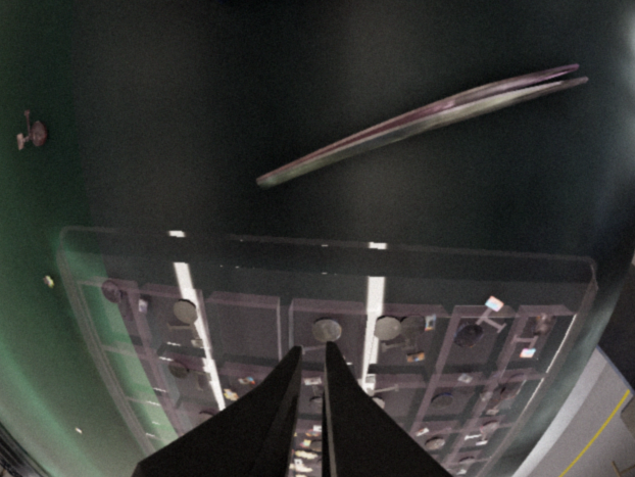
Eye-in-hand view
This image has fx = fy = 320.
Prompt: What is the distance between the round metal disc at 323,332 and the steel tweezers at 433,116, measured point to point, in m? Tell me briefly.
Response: I'd say 0.095 metres.

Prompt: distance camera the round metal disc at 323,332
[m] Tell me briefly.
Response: It's about 0.133 metres away.

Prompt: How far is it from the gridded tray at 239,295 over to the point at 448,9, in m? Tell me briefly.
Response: They're about 0.131 metres apart.

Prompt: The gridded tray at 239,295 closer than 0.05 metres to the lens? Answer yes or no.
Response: no

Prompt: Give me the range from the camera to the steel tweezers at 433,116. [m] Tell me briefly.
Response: I'd estimate 0.094 metres.

